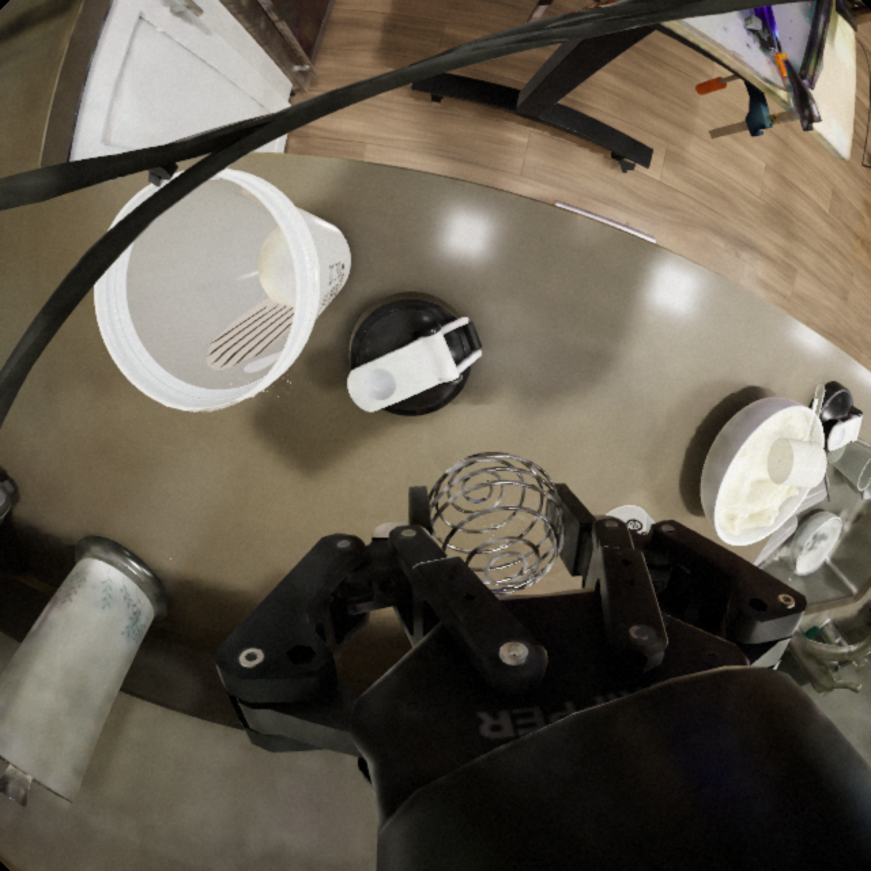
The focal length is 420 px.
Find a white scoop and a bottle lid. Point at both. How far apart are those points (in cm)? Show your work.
White scoop: pixel (785, 453), depth ≈ 29.2 cm
Bottle lid: pixel (398, 369), depth ≈ 28.1 cm
Gap in the image plane ≈ 35.3 cm
Depth gap = 29.2 - 28.1 = 1.1 cm
Total distance = √(gap in the image plane² + depth gap²) = √(35.3² + 1.1²) = 35.3 cm
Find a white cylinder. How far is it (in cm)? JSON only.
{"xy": [89, 649], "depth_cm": 29.5}
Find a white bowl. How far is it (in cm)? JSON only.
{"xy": [712, 467], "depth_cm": 33.6}
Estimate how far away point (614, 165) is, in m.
1.021
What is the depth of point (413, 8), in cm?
77.5
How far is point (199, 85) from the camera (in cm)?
41.6
